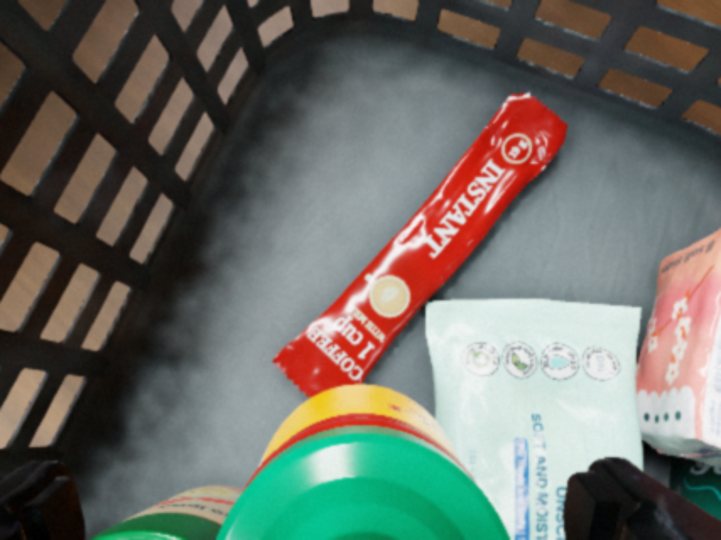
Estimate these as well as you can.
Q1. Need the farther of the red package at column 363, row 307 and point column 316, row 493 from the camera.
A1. The red package at column 363, row 307

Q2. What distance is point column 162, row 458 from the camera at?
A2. 22.3 cm

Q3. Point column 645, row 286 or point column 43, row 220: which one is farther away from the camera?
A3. Point column 645, row 286

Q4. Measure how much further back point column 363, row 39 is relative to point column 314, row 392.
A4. 3.4 cm

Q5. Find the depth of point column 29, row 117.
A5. 14.3 cm

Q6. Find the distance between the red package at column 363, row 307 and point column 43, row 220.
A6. 11.4 cm

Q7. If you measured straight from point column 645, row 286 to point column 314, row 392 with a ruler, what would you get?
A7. 14.4 cm

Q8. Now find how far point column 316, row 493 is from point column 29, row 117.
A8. 12.3 cm

